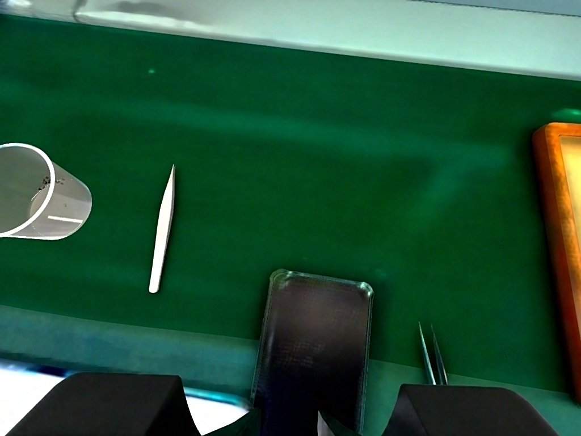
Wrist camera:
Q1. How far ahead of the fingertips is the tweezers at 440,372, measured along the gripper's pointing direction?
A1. 0.062 meters

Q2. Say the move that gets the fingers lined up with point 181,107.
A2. left: 0.112 meters; up: 0.165 meters

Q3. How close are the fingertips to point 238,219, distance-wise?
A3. 0.149 meters

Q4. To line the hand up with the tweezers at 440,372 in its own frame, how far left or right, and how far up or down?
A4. right: 0.110 meters; down: 0.032 meters

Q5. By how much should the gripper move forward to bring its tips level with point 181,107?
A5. 0.180 meters

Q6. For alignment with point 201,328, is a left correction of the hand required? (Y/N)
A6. Y

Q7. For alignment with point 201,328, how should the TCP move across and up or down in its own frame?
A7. left: 0.072 meters; down: 0.011 meters

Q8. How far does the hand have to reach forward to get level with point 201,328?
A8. 0.079 meters

